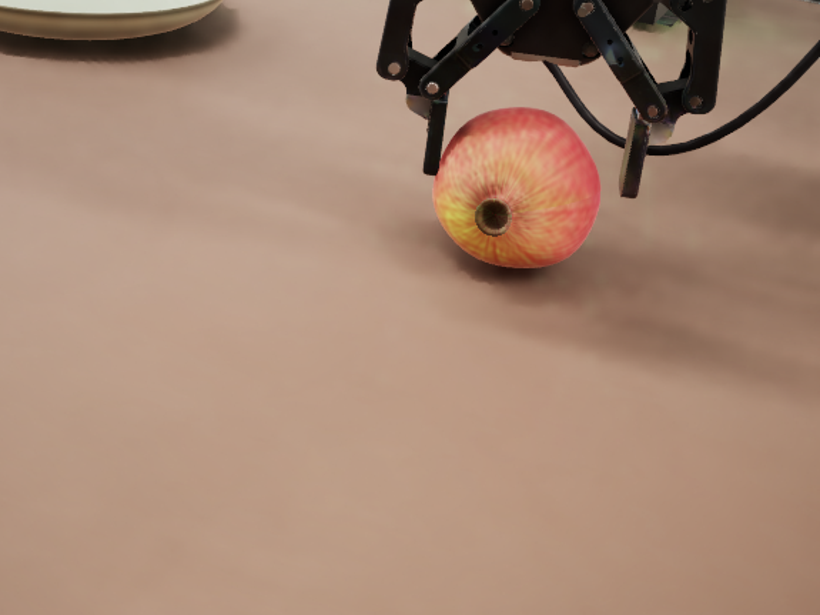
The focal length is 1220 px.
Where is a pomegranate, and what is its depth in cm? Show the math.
Location: (496, 190)
Edges: (433, 187), (600, 187)
Span in the image = 600 - 433 = 167 px
Real span: about 7.6 cm
Depth = focal length * real span / span in the image = 1220 * 7.6 / 167 = 55.5 cm
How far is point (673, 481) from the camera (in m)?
0.438
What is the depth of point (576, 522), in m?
0.411
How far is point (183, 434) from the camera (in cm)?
43.1
